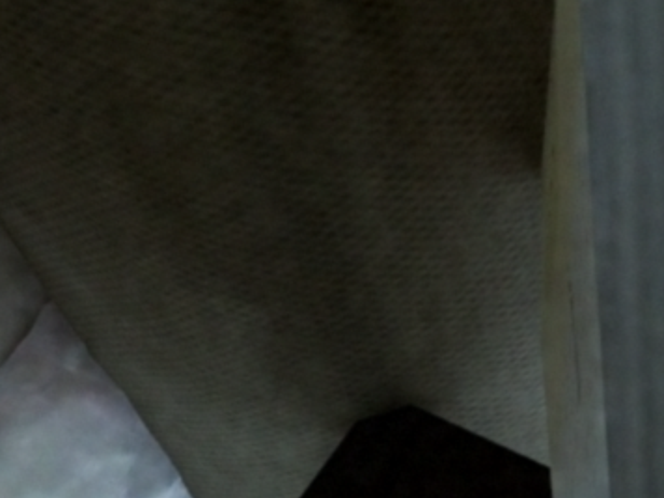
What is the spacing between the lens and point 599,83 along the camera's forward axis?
3.1 centimetres

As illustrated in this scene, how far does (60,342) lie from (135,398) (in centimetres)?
3.2

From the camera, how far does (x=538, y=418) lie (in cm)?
35.2

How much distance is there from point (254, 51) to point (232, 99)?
1.4 cm

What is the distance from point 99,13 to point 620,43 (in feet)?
0.74

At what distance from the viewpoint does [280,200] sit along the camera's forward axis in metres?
0.27

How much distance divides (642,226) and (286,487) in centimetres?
35.0

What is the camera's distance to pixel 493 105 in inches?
10.49

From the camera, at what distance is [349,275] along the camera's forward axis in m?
0.29

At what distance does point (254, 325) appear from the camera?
30.9 centimetres

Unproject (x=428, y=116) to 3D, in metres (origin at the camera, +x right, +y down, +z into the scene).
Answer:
(0.023, -0.031, 0.261)

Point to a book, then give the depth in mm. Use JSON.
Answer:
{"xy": [646, 459], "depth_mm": 39}

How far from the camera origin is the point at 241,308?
1.001 feet

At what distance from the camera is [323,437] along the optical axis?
0.34 meters

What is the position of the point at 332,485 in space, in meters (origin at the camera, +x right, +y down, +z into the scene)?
(0.001, 0.068, 0.324)
